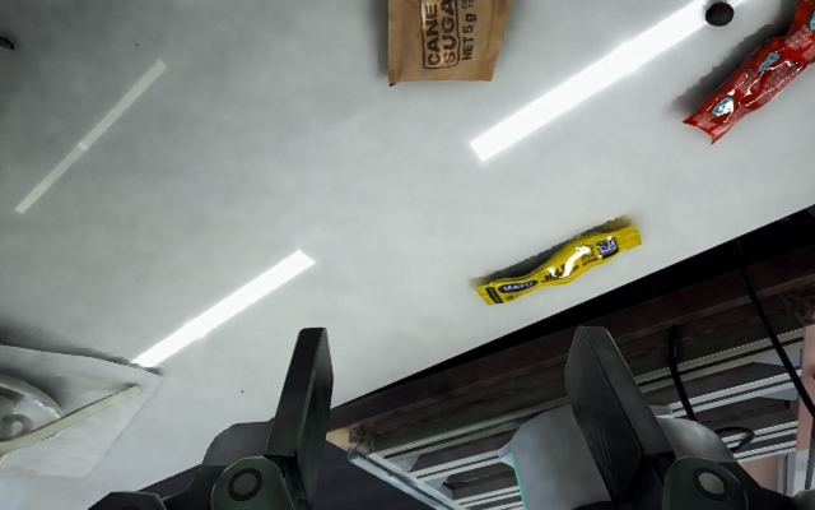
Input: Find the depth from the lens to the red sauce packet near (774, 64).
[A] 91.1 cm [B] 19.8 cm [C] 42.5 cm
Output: B
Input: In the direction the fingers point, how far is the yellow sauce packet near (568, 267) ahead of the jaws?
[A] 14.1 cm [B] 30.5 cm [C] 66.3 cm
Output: A
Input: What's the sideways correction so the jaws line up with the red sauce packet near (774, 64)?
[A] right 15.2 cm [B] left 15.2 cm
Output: A
